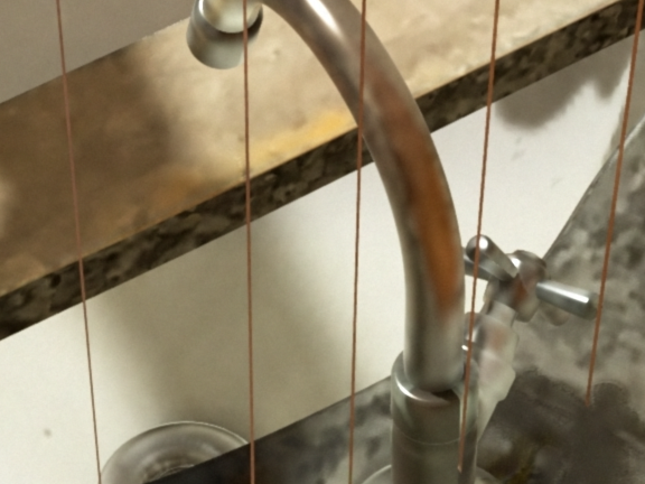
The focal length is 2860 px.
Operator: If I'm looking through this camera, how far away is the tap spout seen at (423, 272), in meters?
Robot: Maybe 0.733 m.
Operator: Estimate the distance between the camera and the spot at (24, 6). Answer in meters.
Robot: Its depth is about 1.066 m.
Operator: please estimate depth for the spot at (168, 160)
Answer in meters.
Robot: Maybe 0.889 m.
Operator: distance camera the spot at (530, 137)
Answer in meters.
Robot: It's about 1.076 m away.
